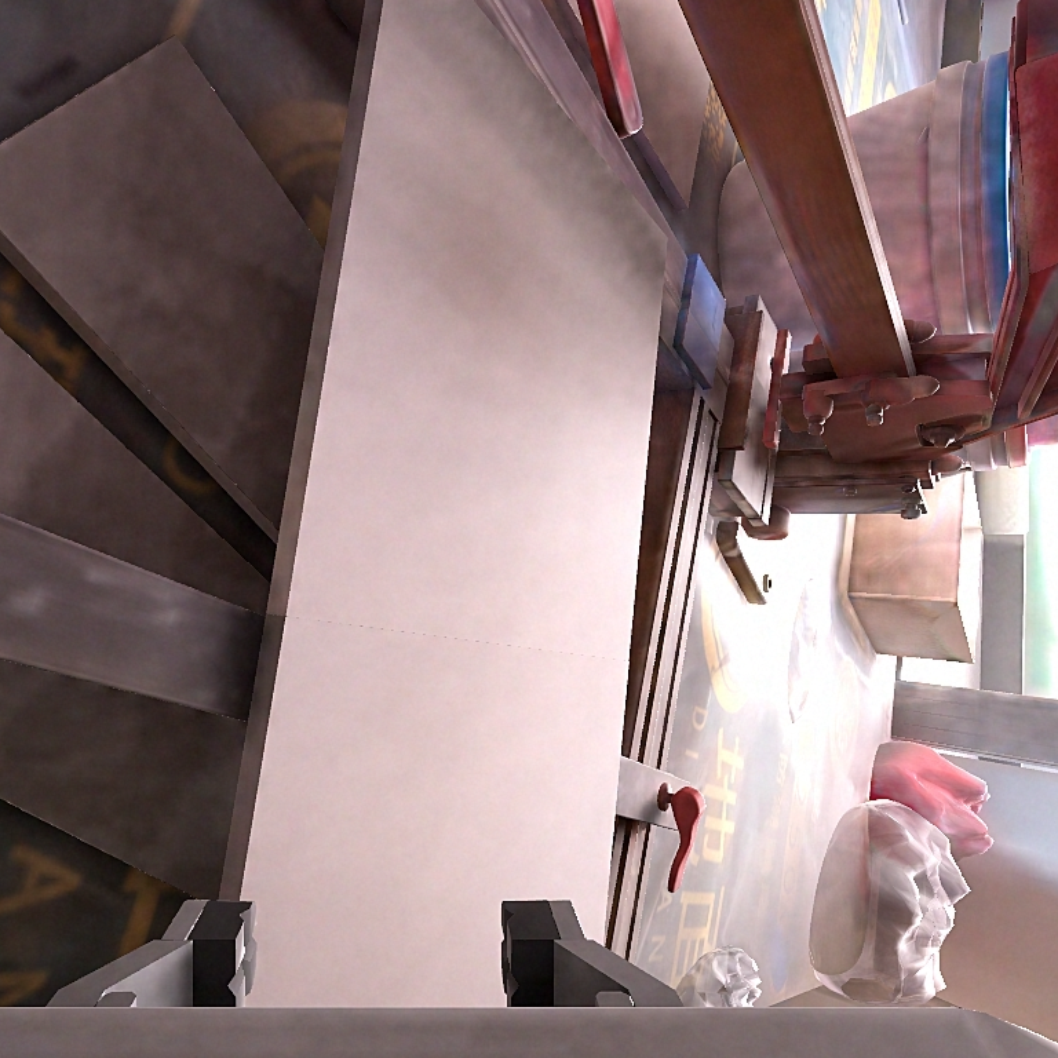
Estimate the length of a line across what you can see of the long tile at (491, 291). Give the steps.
Actual span ~ 23.6 cm
Opposite edges: (447, 637), (522, 60)
Apparent span = sqrt((522 - 447)**2 + (637 - 60)**2) = 582 px
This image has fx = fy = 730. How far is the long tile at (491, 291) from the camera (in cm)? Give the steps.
Distance = focal length * actual span / apparent span = 730 * 23.6 / 582 = 29.6 cm
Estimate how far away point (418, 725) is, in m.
0.253
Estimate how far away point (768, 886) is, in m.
0.754
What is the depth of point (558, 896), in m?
0.323
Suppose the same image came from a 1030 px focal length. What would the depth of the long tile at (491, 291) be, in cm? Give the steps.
Distance = focal length * actual span / apparent span = 1030 * 23.6 / 582 = 41.8 cm
